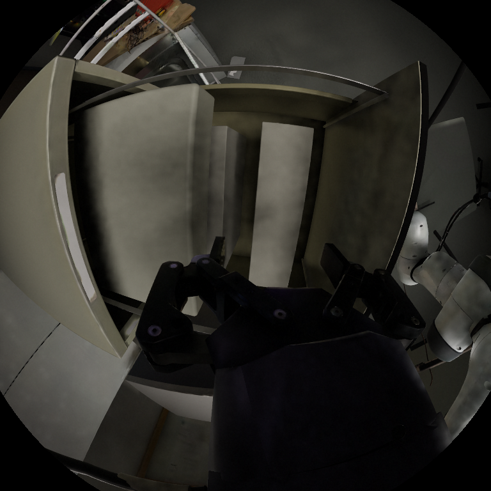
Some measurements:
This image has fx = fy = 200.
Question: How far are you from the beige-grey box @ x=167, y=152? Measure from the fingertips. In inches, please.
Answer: 5.5

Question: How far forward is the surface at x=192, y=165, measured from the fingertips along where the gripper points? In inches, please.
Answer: 1.7

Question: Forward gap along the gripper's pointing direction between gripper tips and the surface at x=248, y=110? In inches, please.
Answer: 9.8

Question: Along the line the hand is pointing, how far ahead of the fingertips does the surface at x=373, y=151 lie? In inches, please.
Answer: 0.6

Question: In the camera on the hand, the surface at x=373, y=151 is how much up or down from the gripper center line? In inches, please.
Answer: up: 3.6

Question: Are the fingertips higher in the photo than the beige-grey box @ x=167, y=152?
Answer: no

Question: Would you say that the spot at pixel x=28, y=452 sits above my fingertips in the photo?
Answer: no

